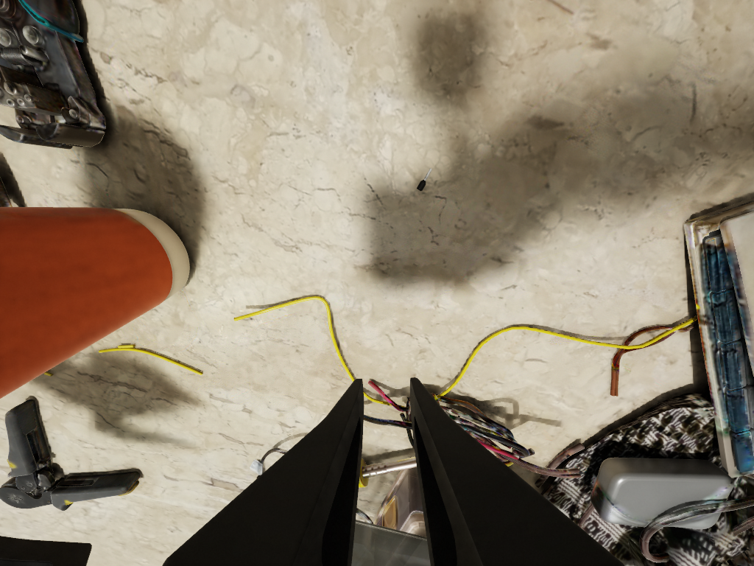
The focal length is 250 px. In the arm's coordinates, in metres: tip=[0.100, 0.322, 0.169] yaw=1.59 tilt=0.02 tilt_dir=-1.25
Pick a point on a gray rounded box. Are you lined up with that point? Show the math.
Gray rounded box: pixel (645, 488)
Spot straight below the gripper: (386, 300)
Gap right in the image ≈ 0.209 m
Gap up in the image ≈ -0.157 m
Image right, in the arm's axes = (cos(yaw), sin(yaw)) = (cos(1.59), sin(1.59)) = (-0.019, 1.000)
Image up, in the arm's axes = (-sin(yaw), cos(yaw)) = (-1.000, -0.019)
Move = gap right × image right + gap up × image up = 0.209 × (-0.019, 1.000) + (-0.157) × (-1.000, -0.019) = (0.153, 0.212) m
New position = tip + move = (0.100, 0.322) + (0.153, 0.212) = (0.253, 0.534) m
Distance to move = √(0.153² + 0.212²) = 0.261 m
Lined up (within 0.02 m)? 0.261 ≥ 0.02, so no
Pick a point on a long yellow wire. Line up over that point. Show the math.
Long yellow wire: pixel (571, 337)
Spot straight below the gripper: (386, 300)
Gap right in the image ≈ 0.144 m
Gap up in the image ≈ -0.034 m
Image right, in the arm's axes = (cos(yaw), sin(yaw)) = (cos(1.59), sin(1.59)) = (-0.019, 1.000)
Image up, in the arm's axes = (-sin(yaw), cos(yaw)) = (-1.000, -0.019)
Move = gap right × image right + gap up × image up = 0.144 × (-0.019, 1.000) + (-0.034) × (-1.000, -0.019) = (0.031, 0.145) m
New position = tip + move = (0.100, 0.322) + (0.031, 0.145) = (0.131, 0.467) m
Distance to move = √(0.031² + 0.145²) = 0.148 m
Already lined up (within 0.02 m)? 0.148 ≥ 0.02, so no
